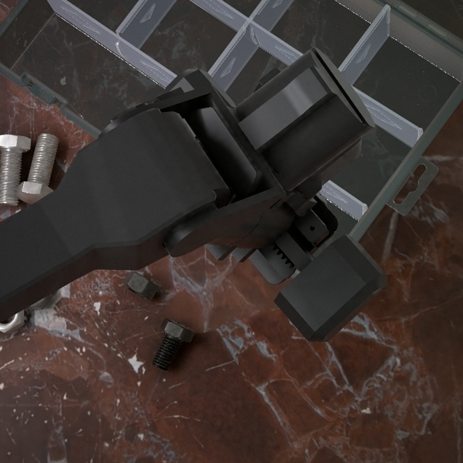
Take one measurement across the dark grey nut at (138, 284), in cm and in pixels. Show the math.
True size ≈ 2.2 cm
Opposite edges: (127, 277), (154, 294)
Size in the image = √((154 - 127)² + (294 - 277)²) = 32 px
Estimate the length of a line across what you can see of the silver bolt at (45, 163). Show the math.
True size ≈ 5.2 cm
Opposite edges: (29, 203), (56, 137)
Size in the image = √((56 - 29)² + (203 - 137)²) = 71 px
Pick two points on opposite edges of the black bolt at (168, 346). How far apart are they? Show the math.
True size ≈ 3.4 cm
Opposite edges: (158, 367), (180, 323)
Size in the image = √((180 - 158)² + (367 - 323)²) = 49 px
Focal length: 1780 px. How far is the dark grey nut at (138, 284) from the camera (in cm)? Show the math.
Depth = focal length × true size / size in the image = 1780 × 2.2 / 32 = 122.4 cm
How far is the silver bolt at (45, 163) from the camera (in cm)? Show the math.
Depth = focal length × true size / size in the image = 1780 × 5.2 / 71 = 130.4 cm
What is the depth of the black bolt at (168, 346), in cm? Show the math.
Depth = focal length × true size / size in the image = 1780 × 3.4 / 49 = 123.5 cm
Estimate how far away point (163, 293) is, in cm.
125.5
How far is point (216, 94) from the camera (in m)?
0.99
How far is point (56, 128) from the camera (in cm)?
129.3
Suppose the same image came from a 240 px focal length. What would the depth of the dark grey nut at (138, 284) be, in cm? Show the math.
Depth = focal length × true size / size in the image = 240 × 2.2 / 32 = 16.5 cm
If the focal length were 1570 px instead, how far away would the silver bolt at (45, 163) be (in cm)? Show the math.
Depth = focal length × true size / size in the image = 1570 × 5.2 / 71 = 115.0 cm
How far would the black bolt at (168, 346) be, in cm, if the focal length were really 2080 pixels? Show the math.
Depth = focal length × true size / size in the image = 2080 × 3.4 / 49 = 144.3 cm
